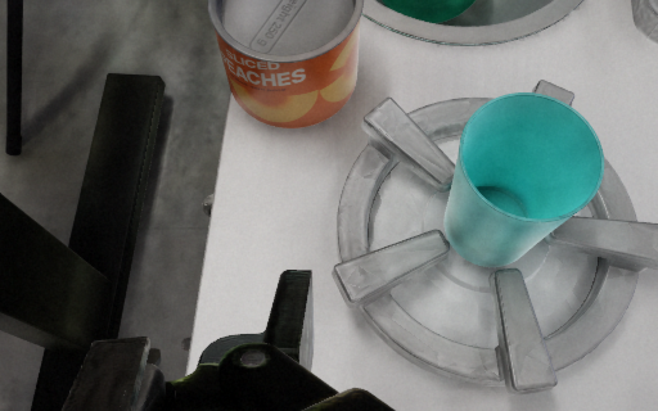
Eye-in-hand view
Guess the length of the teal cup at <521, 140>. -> 2.8 inches
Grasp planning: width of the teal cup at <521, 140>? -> 1.9 inches
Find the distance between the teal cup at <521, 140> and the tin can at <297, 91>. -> 3.8 inches
